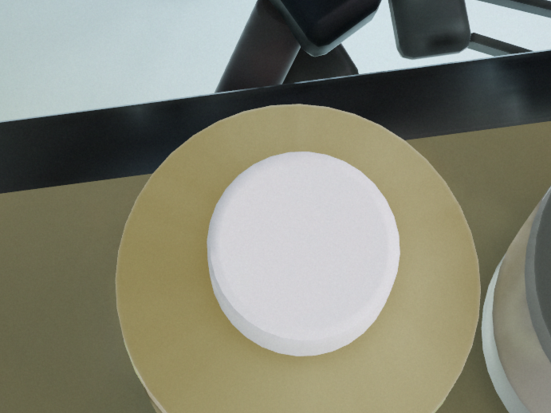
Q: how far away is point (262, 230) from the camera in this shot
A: 0.42 m
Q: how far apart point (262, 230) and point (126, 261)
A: 0.06 m
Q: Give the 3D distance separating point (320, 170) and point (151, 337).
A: 0.06 m
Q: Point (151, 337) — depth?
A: 0.46 m
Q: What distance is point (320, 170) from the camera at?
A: 0.42 m
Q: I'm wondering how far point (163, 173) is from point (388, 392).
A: 0.06 m
